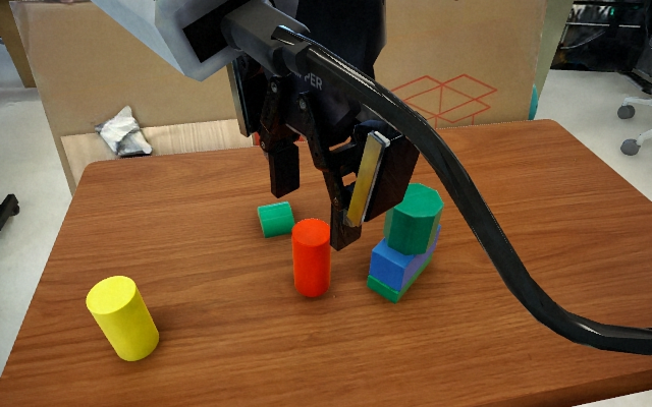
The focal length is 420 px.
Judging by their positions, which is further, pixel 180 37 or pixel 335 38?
pixel 335 38

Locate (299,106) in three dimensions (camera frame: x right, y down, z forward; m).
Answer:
(-0.014, -0.051, 0.217)

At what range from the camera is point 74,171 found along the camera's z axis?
1.645 ft

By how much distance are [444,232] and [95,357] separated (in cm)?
30.8

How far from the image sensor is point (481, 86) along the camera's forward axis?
54.8 centimetres

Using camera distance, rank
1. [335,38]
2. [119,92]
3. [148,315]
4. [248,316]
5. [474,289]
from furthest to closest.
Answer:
1. [119,92]
2. [474,289]
3. [248,316]
4. [148,315]
5. [335,38]

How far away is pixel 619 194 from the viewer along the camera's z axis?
17.55 inches

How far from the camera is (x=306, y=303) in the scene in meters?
0.337

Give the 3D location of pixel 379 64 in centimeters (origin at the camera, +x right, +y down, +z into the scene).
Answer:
(6.6, -17.1, 51.5)

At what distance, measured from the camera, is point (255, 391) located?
28.3 centimetres

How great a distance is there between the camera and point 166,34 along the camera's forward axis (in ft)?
0.307

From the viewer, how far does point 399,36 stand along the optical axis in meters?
0.504

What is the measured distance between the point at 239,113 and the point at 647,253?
0.381m

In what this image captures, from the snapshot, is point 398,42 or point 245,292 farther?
point 398,42

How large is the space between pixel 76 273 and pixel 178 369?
0.139 meters

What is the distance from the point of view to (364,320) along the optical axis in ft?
1.069

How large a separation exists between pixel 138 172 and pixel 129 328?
0.779ft
